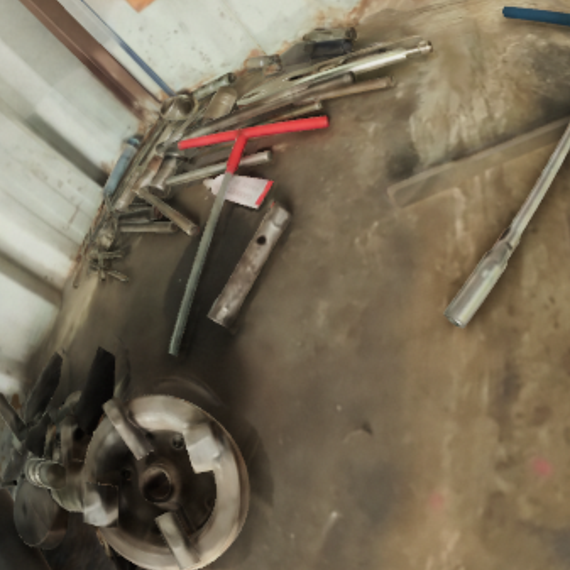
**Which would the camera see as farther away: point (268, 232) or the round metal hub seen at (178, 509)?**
point (268, 232)

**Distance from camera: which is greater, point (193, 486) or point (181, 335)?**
point (181, 335)

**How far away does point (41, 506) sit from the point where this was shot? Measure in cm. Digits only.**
22.7

